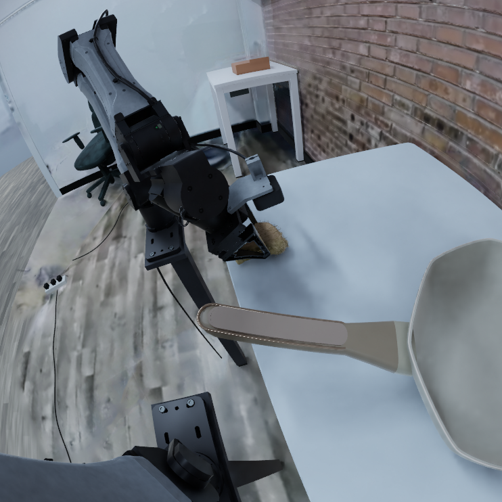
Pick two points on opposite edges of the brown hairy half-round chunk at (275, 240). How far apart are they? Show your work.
Actual size ≈ 5.8 cm
Edges: (264, 221), (282, 251)
Size in pixels = sqrt((282 - 264)^2 + (251 - 221)^2) = 35 px
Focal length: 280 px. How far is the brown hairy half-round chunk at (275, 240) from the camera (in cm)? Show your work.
Depth = focal length * actual size / size in pixels = 280 * 5.8 / 35 = 46.4 cm
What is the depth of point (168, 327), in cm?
124.0
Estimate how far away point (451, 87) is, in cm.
58.5
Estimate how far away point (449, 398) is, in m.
0.252
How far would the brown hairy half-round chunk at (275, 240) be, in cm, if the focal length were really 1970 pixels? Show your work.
Depth = focal length * actual size / size in pixels = 1970 * 5.8 / 35 = 326.5 cm
